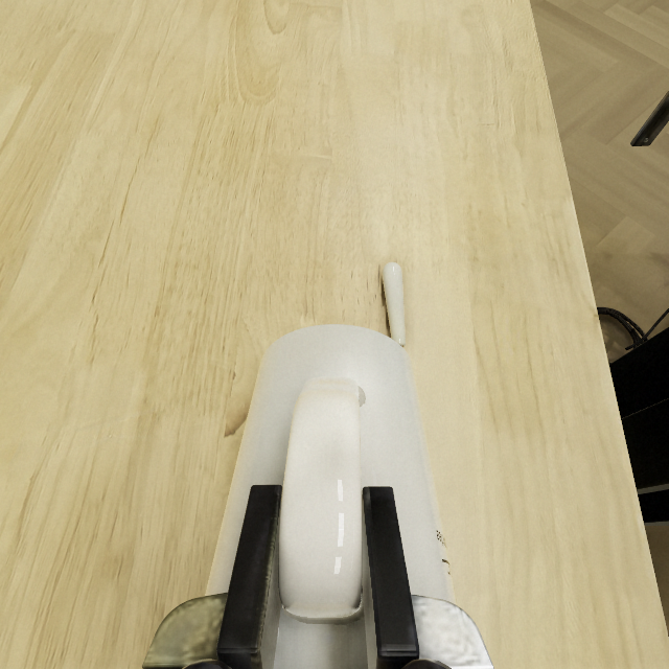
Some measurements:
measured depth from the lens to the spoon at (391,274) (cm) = 30.3
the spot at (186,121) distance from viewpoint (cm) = 37.2
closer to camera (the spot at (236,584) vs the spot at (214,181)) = spot at (236,584)
